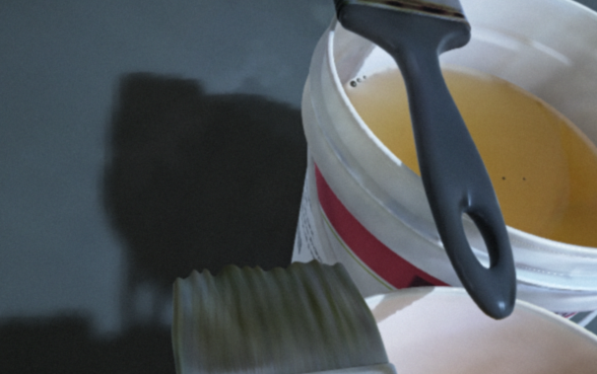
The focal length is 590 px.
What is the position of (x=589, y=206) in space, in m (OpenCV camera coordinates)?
(0.147, 0.010, 0.300)

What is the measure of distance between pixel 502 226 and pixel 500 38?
185 millimetres

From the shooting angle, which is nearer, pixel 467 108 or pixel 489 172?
pixel 489 172

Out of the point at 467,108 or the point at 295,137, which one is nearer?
the point at 467,108

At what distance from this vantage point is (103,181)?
41.0 cm

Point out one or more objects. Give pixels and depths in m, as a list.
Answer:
- grey handled brush [442,137]: 0.207 m

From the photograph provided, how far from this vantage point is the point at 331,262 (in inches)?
10.69

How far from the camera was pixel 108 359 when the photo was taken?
33.3cm

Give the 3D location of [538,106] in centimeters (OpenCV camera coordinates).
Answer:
(14.0, -4.7, 34.5)

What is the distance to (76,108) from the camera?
1.469ft

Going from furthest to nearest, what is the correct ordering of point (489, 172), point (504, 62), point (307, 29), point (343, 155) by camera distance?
point (307, 29) > point (504, 62) > point (489, 172) > point (343, 155)

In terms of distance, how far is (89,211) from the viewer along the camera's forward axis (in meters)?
0.39

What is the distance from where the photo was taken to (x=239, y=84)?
501 millimetres

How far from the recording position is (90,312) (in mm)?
348

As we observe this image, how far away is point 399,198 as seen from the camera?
220mm

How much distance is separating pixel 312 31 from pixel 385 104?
0.27m

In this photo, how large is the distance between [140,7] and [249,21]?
101 millimetres

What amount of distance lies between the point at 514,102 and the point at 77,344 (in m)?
0.29
